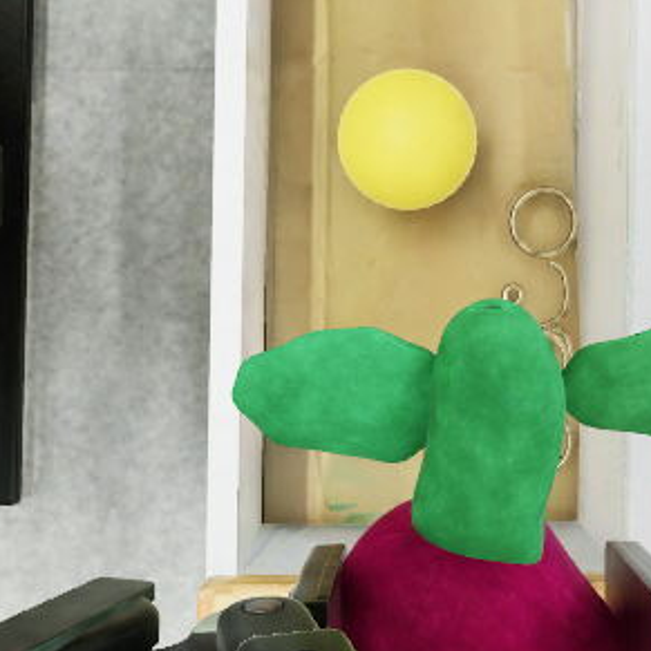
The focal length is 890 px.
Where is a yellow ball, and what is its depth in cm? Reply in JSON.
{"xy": [397, 157], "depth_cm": 36.5}
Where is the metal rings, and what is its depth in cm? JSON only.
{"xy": [567, 354], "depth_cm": 42.6}
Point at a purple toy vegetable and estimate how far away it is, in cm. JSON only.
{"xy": [432, 618], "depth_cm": 13.2}
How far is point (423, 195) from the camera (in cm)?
38.0
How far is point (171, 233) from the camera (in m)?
0.889
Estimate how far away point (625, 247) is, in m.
0.340
